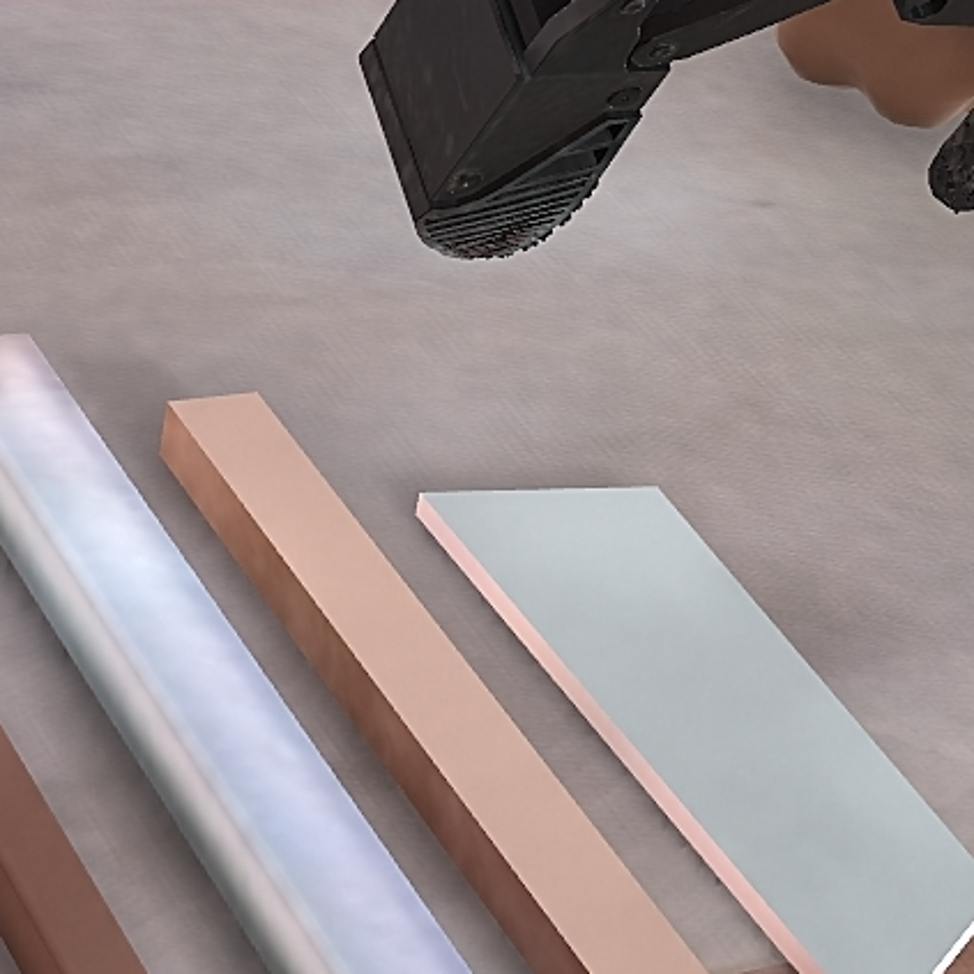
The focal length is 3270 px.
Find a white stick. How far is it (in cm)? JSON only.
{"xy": [139, 650], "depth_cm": 55.0}
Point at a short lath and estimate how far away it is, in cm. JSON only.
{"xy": [328, 613], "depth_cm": 58.0}
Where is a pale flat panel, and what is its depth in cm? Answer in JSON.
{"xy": [687, 721], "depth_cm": 58.7}
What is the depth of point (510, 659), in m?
0.60
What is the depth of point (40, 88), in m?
0.75
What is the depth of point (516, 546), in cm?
62.2
